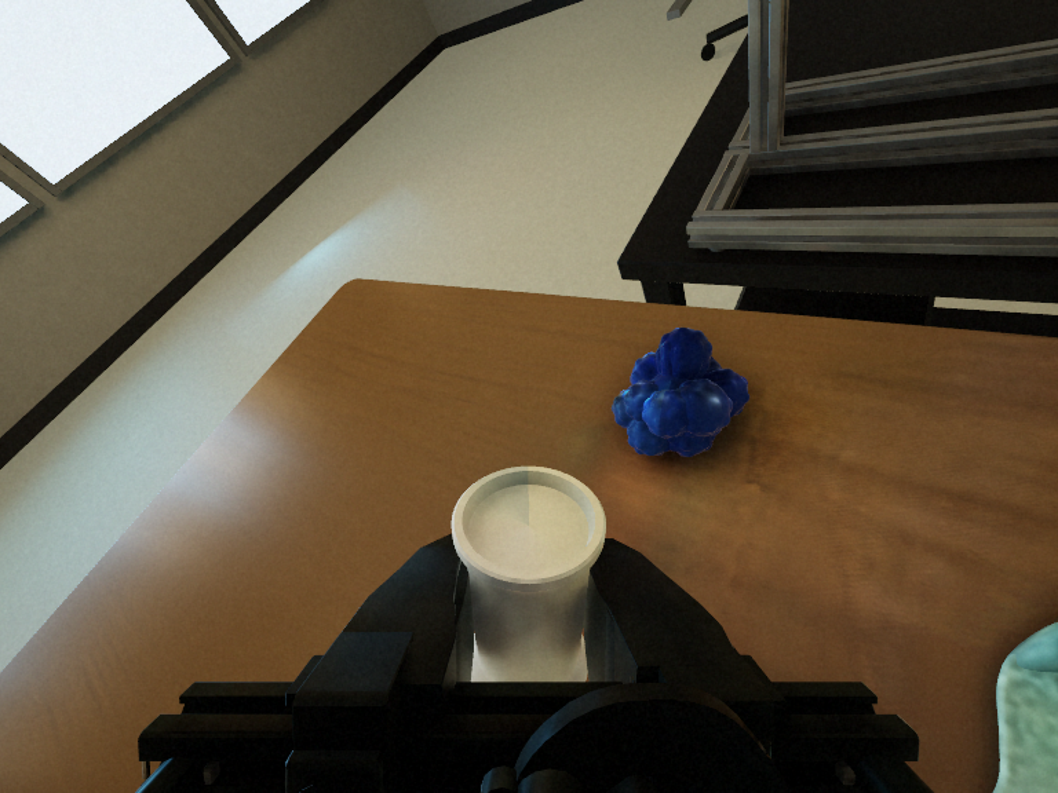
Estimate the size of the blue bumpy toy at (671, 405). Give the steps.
Real span: about 4.5 cm
Opposite edges: (629, 445), (717, 362)
Apparent span = sqrt((717 - 629)^2 + (445 - 362)^2) = 121 px
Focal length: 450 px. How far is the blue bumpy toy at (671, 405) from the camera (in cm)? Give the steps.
Distance from the camera = focal length * real span / apparent span = 450 * 4.5 / 121 = 16.7 cm
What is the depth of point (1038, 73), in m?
0.311
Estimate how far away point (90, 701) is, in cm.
21.5
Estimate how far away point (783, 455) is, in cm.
15.7
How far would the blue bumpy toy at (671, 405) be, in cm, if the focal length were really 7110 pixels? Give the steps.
Distance from the camera = focal length * real span / apparent span = 7110 * 4.5 / 121 = 264.4 cm
